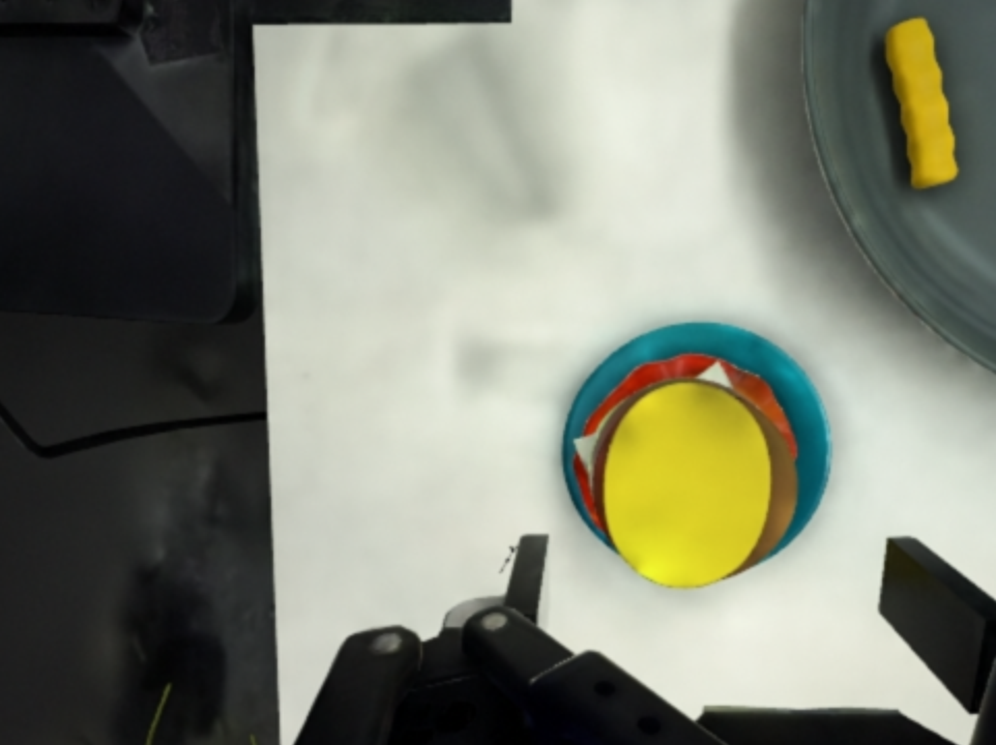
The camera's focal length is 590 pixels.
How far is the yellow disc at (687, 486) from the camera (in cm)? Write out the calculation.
Real span ≈ 7.0 cm
Edges: (687, 383), (687, 587)
Span in pixels = 587 - 383 = 204 px
Distance = focal length * real span / span in pixels = 590 * 7.0 / 204 = 20.2 cm
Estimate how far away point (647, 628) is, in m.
0.247
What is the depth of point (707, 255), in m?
0.225
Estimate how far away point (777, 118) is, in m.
0.216
